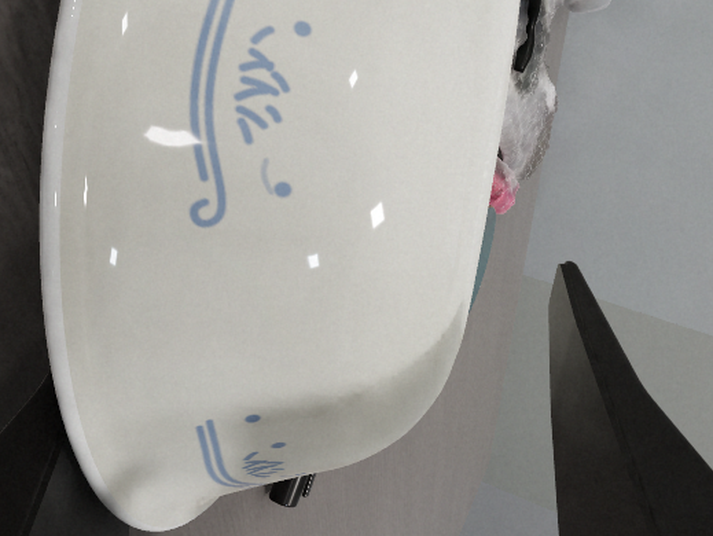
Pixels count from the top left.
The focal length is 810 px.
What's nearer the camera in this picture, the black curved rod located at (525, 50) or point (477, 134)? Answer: point (477, 134)
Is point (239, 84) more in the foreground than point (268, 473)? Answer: Yes
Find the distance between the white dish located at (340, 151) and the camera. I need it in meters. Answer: 0.10
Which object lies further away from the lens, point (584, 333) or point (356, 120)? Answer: point (584, 333)
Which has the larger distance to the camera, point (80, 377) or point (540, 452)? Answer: point (540, 452)
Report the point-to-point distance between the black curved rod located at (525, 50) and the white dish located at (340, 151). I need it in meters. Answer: 0.31
